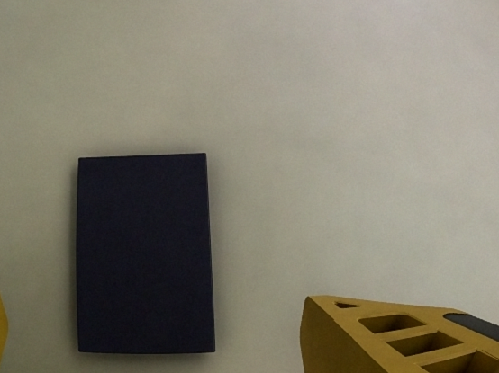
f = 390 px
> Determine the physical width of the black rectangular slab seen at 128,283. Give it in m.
~0.048 m.
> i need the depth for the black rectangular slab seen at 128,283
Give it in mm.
~128 mm.
